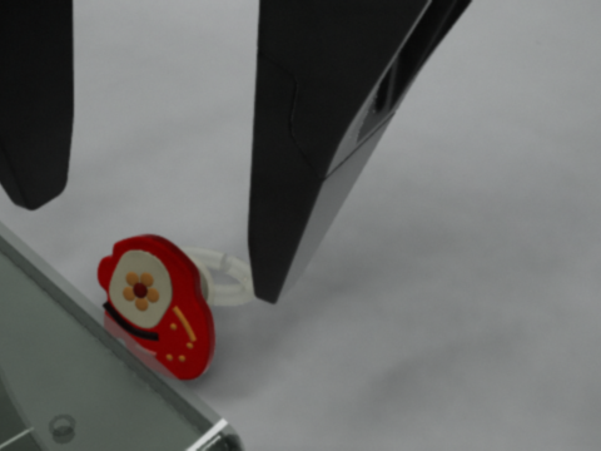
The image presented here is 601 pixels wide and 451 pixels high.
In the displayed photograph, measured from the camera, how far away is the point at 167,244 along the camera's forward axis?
0.159 m

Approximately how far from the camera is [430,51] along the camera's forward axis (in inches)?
5.17

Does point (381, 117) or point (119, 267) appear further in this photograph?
point (119, 267)

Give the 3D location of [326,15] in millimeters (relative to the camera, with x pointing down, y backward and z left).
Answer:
(-23, -97, -3)

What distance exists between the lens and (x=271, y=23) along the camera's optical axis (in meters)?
0.101

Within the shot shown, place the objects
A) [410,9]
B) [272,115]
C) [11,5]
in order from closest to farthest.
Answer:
[410,9]
[272,115]
[11,5]

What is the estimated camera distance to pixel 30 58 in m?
0.151

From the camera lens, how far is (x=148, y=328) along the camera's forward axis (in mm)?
163

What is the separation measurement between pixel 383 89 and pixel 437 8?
0.044 feet

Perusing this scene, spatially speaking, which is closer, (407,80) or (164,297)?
(407,80)

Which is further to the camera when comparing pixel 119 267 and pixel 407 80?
pixel 119 267

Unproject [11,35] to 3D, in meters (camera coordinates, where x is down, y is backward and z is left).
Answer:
(-0.031, -0.145, 0.047)

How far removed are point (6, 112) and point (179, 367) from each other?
0.177 ft

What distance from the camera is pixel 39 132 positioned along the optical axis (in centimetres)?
15.6

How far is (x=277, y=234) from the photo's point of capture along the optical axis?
130 mm

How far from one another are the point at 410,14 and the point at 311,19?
0.012 metres

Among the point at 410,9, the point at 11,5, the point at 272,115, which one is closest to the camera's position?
the point at 410,9

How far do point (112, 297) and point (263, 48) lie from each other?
74 mm

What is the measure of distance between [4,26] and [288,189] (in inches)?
2.27

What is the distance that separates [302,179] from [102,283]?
0.199 feet

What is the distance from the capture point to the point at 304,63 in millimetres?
103

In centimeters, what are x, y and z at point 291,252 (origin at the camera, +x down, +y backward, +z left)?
(0.4, -13.2, 0.1)

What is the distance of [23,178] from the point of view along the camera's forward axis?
0.512 feet
